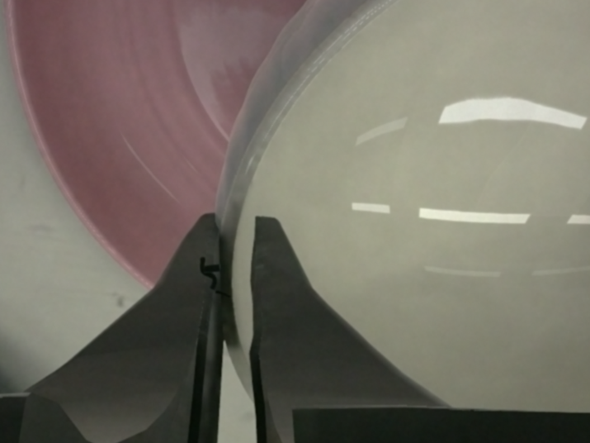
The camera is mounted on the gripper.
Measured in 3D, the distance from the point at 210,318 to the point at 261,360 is 12 mm.
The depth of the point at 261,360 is 88 mm.
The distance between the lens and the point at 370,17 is 117 mm.
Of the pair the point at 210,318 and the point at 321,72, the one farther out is the point at 321,72.
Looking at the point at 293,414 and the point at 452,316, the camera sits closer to the point at 293,414.
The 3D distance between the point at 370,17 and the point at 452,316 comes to 100 mm.
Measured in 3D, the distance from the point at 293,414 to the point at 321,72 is 140 mm.
